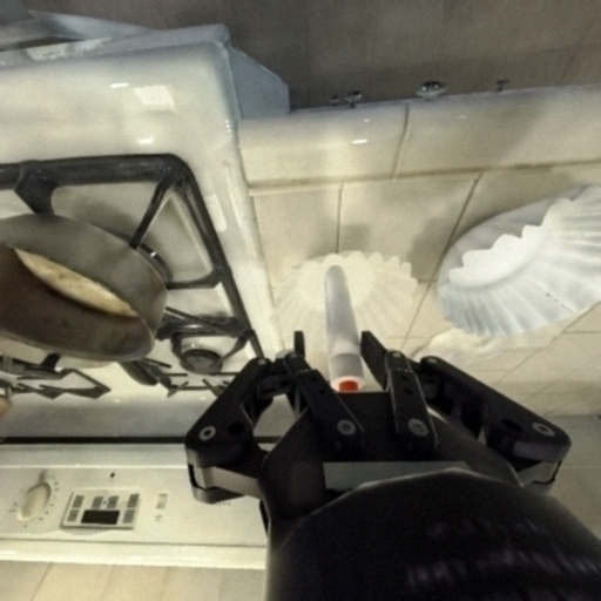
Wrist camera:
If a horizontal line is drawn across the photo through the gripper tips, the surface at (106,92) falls above it.
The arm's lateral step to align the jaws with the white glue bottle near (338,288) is 0.01 m to the right.
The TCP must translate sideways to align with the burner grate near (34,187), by 0.24 m to the left.
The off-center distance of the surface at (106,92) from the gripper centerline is 0.16 m to the left.
